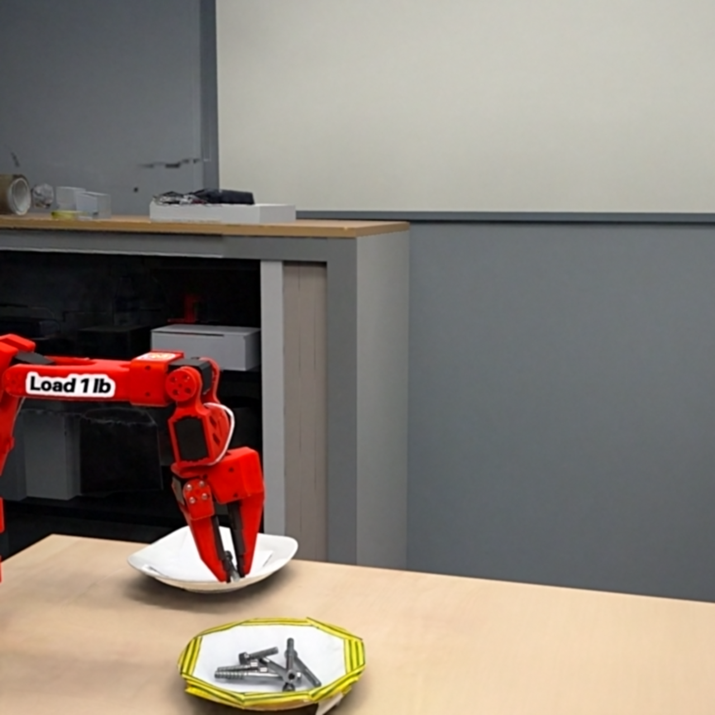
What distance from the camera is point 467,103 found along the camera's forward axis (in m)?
2.390

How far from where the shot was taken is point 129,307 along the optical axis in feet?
8.027

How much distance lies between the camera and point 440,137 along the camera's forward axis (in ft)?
7.935

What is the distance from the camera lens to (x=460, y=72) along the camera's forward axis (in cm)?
238.4

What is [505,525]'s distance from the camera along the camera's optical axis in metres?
2.523

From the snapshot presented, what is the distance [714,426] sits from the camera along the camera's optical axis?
234.9 centimetres

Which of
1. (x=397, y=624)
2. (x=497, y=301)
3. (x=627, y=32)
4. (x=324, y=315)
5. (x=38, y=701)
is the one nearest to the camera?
(x=38, y=701)

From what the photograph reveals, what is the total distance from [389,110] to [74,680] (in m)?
1.860

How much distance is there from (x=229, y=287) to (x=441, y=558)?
33.68 inches

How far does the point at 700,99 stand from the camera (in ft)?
7.374

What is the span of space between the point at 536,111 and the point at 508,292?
0.417 m

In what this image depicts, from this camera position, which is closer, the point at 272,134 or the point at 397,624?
the point at 397,624

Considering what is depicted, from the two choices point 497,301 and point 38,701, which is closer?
point 38,701

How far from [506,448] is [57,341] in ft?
3.577

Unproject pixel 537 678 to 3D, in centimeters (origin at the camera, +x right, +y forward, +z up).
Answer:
(14.1, 81.3, -25.2)

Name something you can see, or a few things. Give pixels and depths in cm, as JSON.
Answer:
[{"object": "white plate", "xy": [170, 546], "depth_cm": 105.5}, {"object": "long grey bolt", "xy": [221, 675], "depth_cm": 78.4}]

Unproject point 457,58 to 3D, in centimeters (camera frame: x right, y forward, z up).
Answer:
(22.9, 238.1, 68.7)

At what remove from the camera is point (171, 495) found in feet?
8.131
